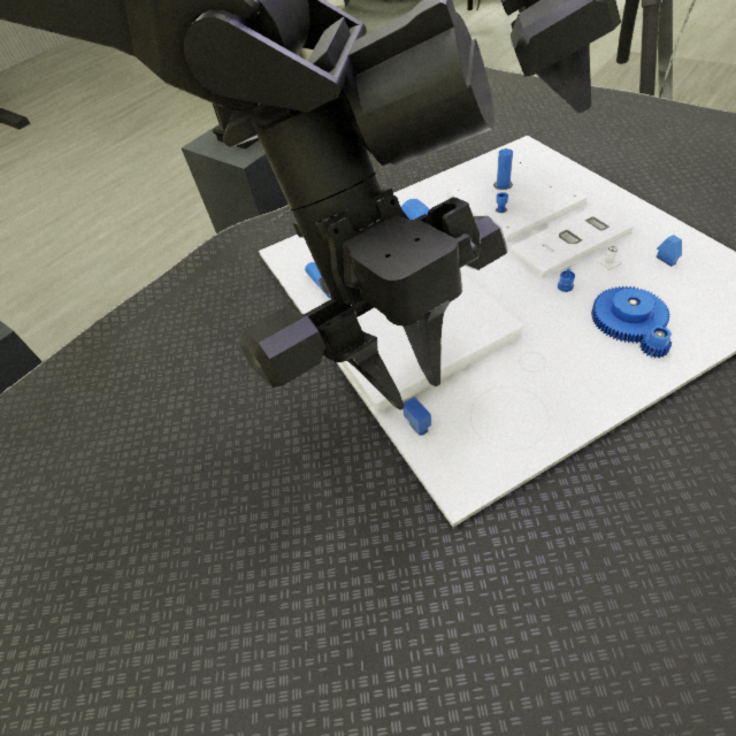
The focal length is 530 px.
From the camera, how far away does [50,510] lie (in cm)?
43.0

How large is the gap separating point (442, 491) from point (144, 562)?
0.226 meters

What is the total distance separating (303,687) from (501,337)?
303 mm

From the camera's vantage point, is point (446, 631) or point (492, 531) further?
point (492, 531)

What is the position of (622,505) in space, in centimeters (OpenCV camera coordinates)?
(17.9, 9.7, 37.4)

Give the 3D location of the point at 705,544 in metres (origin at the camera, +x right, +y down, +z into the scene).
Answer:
(0.223, 0.117, 0.351)

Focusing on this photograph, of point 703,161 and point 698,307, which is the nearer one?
point 698,307

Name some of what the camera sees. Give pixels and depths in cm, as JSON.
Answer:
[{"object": "blue plug block", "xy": [412, 407], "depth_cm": 41.0}, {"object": "blue peg", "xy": [501, 170], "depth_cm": 59.2}]

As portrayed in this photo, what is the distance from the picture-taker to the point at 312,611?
35.5 centimetres

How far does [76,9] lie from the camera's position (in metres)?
0.262

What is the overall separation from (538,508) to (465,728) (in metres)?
0.146

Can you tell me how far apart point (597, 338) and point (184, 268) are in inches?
17.49

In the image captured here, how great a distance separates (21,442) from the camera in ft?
1.570

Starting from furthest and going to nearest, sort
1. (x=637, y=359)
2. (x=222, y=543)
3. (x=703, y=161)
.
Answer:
1. (x=703, y=161)
2. (x=637, y=359)
3. (x=222, y=543)

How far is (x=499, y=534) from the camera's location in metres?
0.372

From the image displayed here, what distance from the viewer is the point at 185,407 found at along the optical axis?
480mm

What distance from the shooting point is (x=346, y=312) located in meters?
0.336

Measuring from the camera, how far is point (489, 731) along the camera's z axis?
30.1 cm
